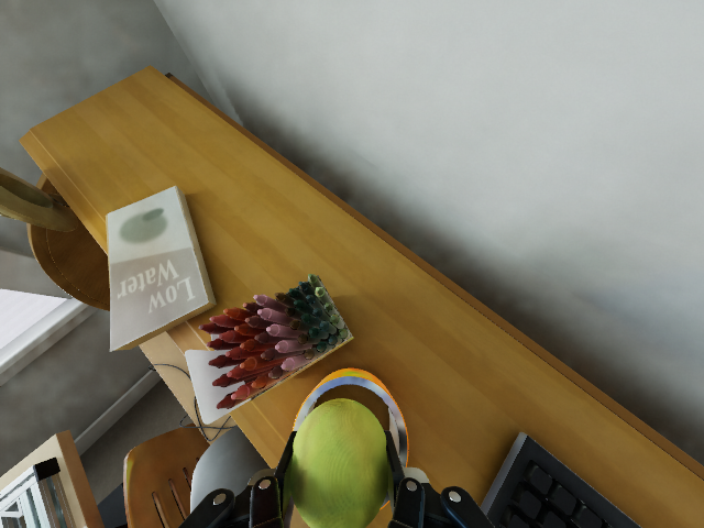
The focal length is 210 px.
Looking at this photo, what's the depth of the boxed crayons located at 336,321? Report lengths in inches. A rough figure will do.
6
Given the orange tape roll located at 400,441 and the green ball located at 333,439, return the one farther from the camera.
orange tape roll
What's the depth of the book located at 142,288 in this frame? Report lengths in inches. A rough figure will do.
9
For the log: distance between the green ball located at 333,439 and the orange tape roll located at 400,441? Report lengths in inches. A rough figure will do.
3
Pick the farther one: the spot at 637,275 or the spot at 59,100.
spot at 59,100
Please tell me the depth of the spot at 697,438 as seen from the camera. Report lengths in inches. A rough figure will do.
12
I'm trying to tell which is farther from the camera, the spot at 460,260 or the spot at 139,514.
spot at 139,514
